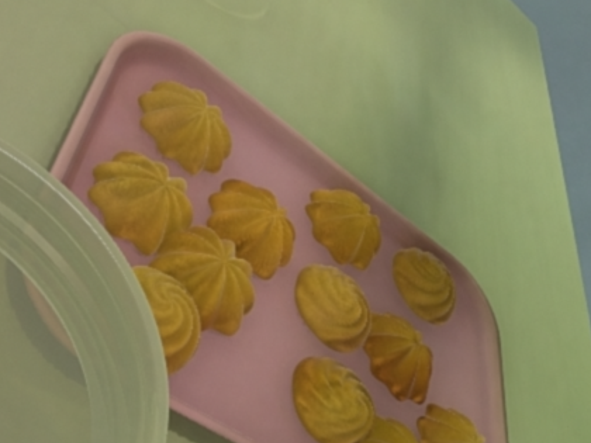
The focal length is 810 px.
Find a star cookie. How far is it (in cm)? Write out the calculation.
Position in the image: (154, 198)
Endpoints: (111, 159), (167, 234)
Span in pixels = √((167 - 111)² + (234 - 159)²) = 94 px
Real span ≈ 3.6 cm
Distance from the camera = focal length · real span / span in pixels = 810 · 3.6 / 94 = 31.0 cm
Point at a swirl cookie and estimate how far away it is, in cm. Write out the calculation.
Position in the image: (331, 319)
Endpoints: (306, 265), (360, 347)
Span in pixels = √((360 - 306)² + (347 - 265)²) = 98 px
Real span ≈ 4.2 cm
Distance from the camera = focal length · real span / span in pixels = 810 · 4.2 / 98 = 34.7 cm
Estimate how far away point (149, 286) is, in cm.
26.2
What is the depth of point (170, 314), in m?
0.262
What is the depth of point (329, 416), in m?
0.301
